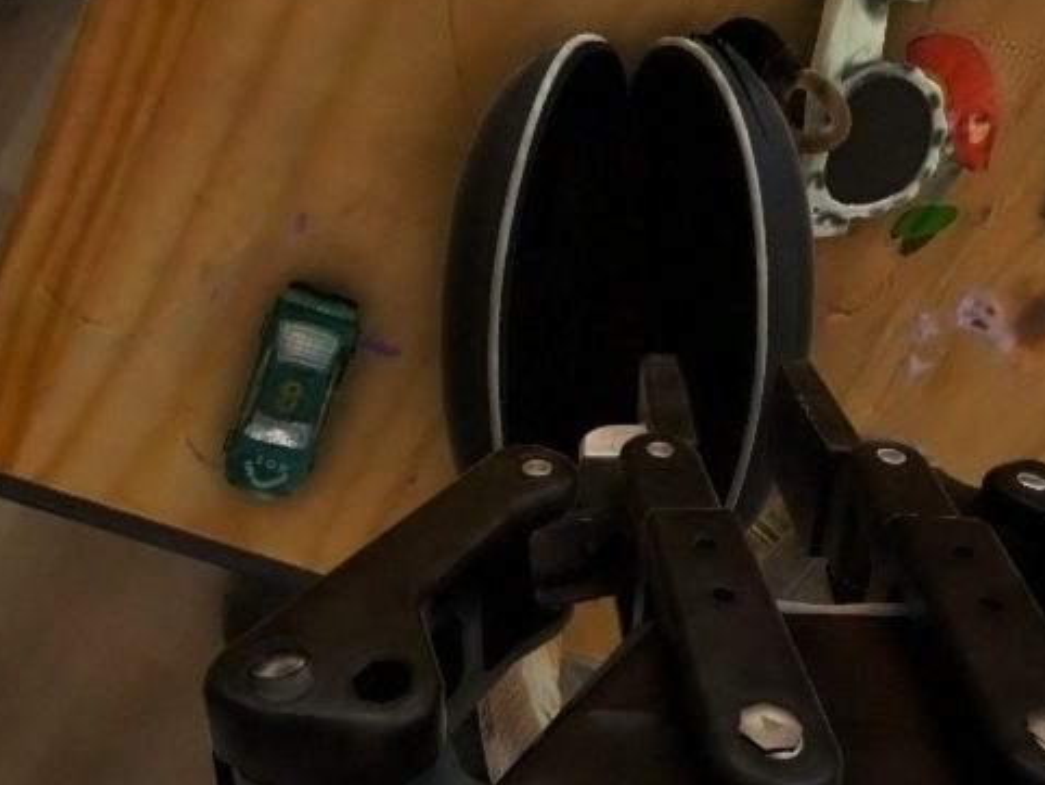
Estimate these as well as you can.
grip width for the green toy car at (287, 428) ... 25 mm
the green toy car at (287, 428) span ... 72 mm
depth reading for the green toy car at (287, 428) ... 260 mm
